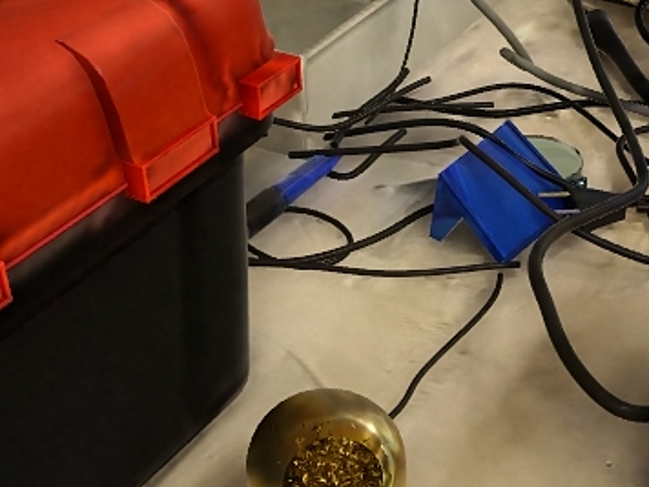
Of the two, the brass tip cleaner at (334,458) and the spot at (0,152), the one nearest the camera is the spot at (0,152).
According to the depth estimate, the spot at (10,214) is 15.2 in from the camera.
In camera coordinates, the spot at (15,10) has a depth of 16.8 in.
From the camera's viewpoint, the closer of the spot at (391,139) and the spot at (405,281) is the spot at (405,281).
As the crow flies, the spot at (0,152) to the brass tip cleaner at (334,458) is 6.5 in.
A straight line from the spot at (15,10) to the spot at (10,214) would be 3.3 in long.
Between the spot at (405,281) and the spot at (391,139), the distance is 6.0 in.
